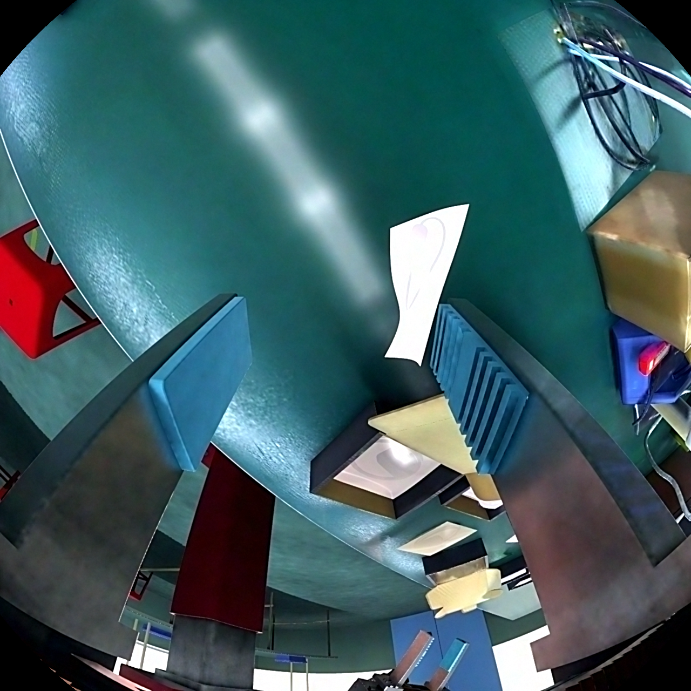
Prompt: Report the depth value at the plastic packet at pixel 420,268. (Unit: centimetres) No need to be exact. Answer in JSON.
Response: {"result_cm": 17}

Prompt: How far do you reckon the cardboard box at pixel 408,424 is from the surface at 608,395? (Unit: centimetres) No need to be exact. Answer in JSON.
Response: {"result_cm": 28}

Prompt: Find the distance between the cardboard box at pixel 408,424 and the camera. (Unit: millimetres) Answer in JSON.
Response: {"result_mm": 173}

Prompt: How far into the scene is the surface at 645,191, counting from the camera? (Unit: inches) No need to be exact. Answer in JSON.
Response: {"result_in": 5}

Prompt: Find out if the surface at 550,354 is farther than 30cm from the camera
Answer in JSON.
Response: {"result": false}

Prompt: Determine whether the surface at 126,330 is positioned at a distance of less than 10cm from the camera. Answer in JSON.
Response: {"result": false}

